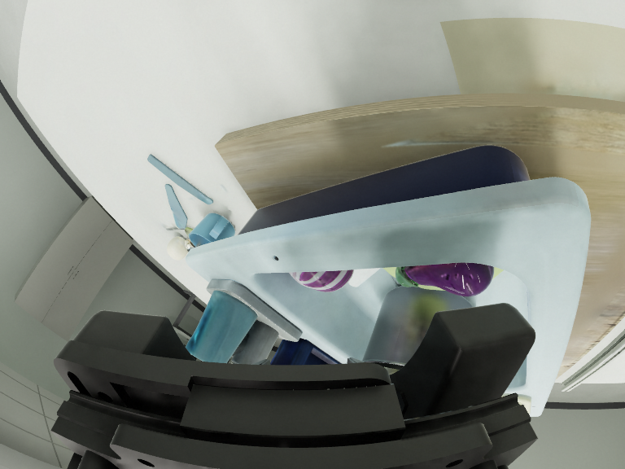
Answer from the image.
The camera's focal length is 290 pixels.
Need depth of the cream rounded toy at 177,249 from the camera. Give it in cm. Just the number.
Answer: 48.1
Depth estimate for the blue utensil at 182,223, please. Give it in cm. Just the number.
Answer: 44.1
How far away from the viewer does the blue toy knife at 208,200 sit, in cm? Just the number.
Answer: 34.5
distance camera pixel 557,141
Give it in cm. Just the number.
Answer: 11.2
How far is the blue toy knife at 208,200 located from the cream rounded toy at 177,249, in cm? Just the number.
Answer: 19.1
